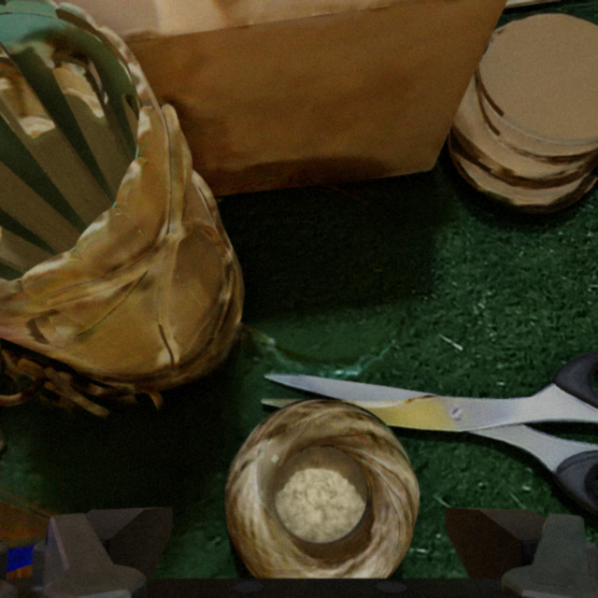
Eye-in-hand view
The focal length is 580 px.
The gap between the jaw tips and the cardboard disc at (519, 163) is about 15.1cm.
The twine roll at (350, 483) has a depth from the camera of 20.6cm.
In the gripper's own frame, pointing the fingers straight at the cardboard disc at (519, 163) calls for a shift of 8.2cm to the right and 12.2cm up.
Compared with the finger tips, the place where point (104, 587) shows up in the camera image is lower.
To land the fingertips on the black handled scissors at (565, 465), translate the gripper 9.3cm to the right, 0.9cm up and 3.4cm forward.
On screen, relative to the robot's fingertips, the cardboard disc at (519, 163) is higher.
